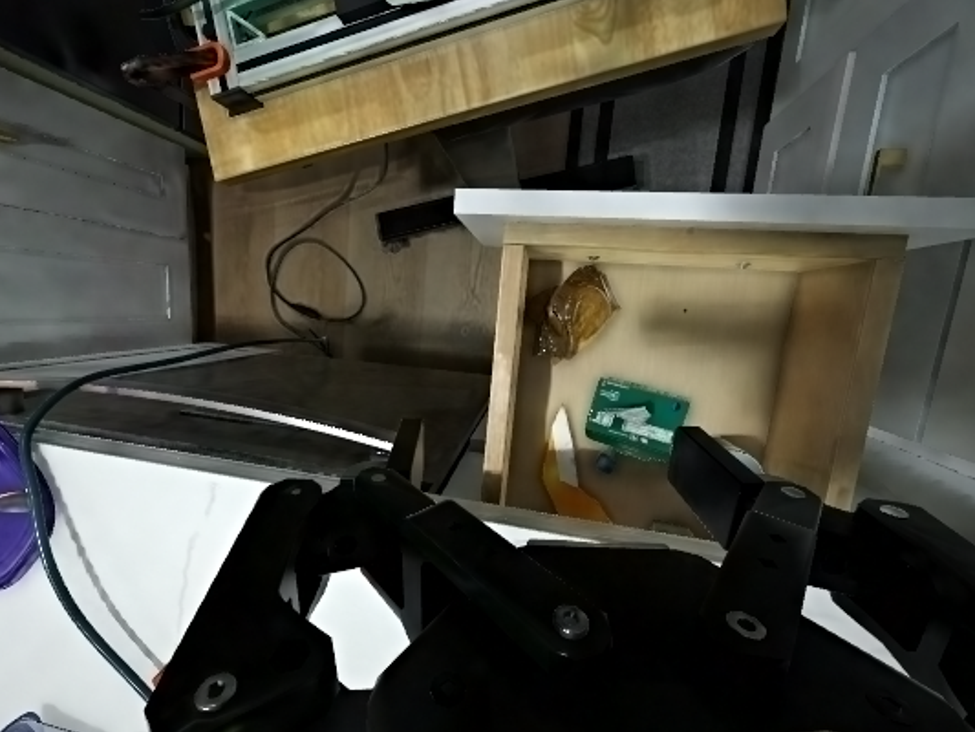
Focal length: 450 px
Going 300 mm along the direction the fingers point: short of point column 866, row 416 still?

Nope

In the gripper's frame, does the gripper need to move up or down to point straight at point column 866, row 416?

Down

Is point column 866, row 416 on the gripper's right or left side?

Right

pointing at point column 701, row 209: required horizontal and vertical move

Right by 140 mm, up by 83 mm

